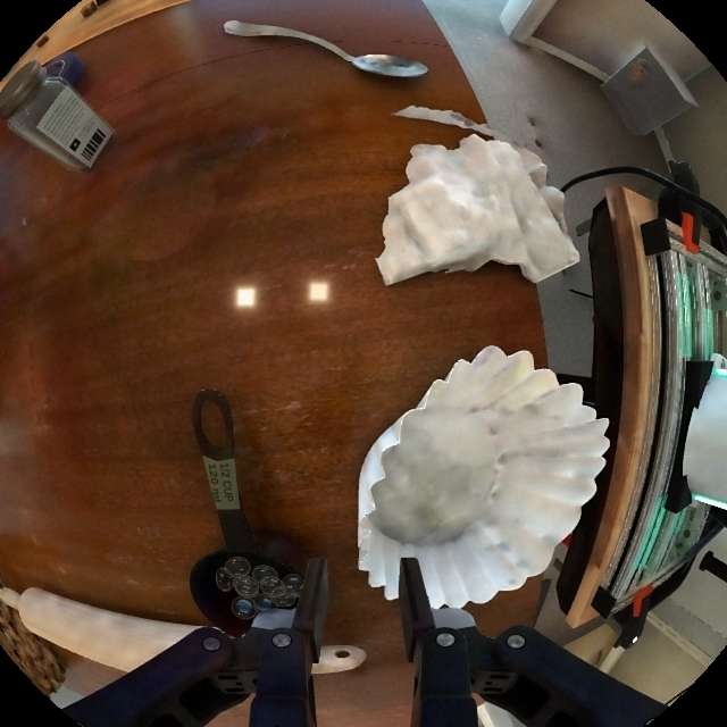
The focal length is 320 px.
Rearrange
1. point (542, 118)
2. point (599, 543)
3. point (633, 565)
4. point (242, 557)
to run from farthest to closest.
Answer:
point (542, 118) > point (599, 543) > point (633, 565) > point (242, 557)

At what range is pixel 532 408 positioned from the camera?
0.562 feet

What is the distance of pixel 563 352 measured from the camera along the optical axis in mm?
1029

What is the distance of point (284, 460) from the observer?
0.180 metres

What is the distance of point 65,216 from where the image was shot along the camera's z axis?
153 millimetres

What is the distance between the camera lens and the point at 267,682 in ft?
0.144

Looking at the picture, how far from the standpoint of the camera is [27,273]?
150 mm

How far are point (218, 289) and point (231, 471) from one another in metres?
0.105

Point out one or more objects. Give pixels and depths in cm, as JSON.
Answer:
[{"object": "white crumpled paper towel", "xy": [456, 199], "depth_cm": 16.0}, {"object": "metal spoon", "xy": [391, 66], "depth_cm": 17.1}, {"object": "black measuring cup", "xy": [285, 554], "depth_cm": 15.3}, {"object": "glass spice jar", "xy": [86, 134], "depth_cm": 12.4}]

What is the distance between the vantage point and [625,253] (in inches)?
10.28

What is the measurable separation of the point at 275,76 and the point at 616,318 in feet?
1.404

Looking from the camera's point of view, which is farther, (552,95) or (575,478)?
(552,95)

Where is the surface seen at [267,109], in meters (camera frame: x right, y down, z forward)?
(-0.068, -0.181, 0.168)

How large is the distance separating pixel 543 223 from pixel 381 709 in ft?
1.583

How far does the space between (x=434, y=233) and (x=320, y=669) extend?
297 millimetres

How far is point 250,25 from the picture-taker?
153 mm

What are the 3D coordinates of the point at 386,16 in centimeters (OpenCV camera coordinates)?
(2.2, -33.4, 17.1)

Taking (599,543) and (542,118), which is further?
(542,118)
